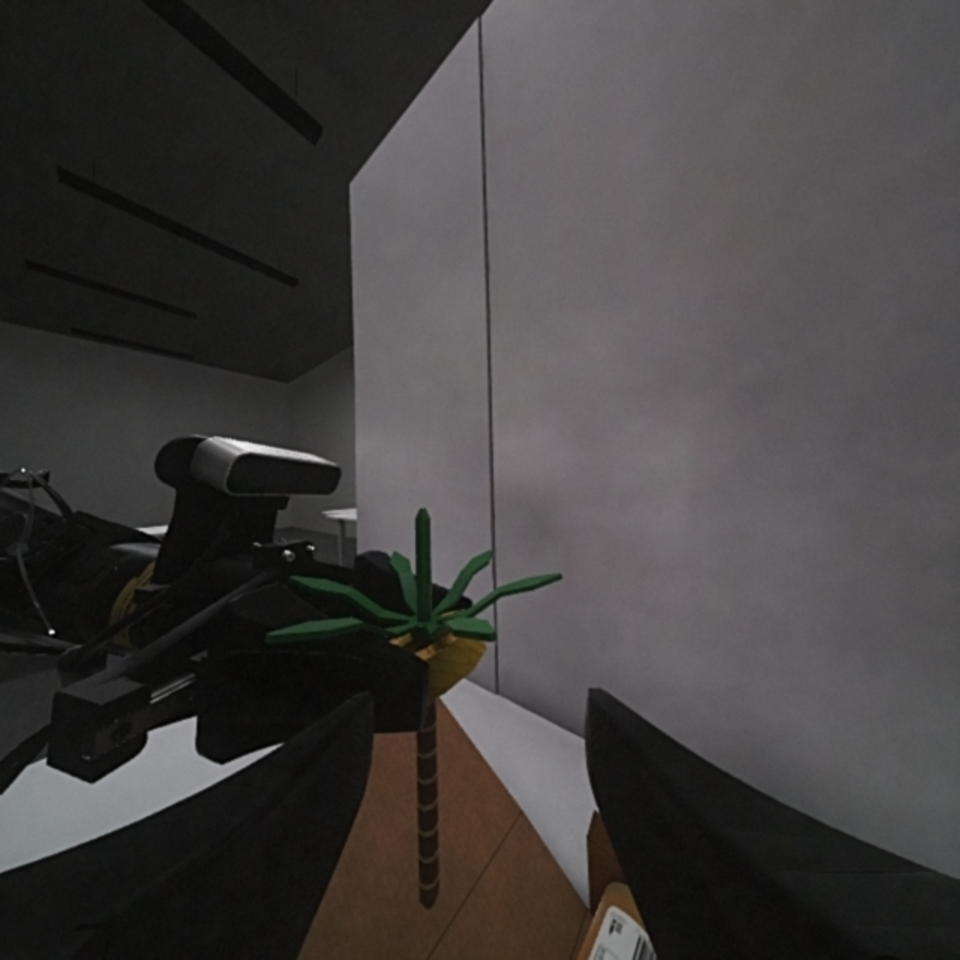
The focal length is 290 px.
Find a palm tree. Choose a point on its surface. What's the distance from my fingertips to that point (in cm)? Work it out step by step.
Where the fingertips would meet: at (478, 724), depth: about 8.4 cm
Palm tree: at (467, 626), depth: about 9.0 cm
Forward = object depth - fingertip depth = 9.0 - 8.4 = 0.6 cm
Right of the fingertips: about -0.4 cm
Down from the fingertips: about -2.6 cm
Total distance = sqrt(forward^2 + right^2 + down^2) = sqrt(0.6^2 + (-0.4)^2 + (-2.6)^2) = 2.7 cm
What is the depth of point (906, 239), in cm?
21.1
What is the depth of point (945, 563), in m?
0.205
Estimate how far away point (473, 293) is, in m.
0.471
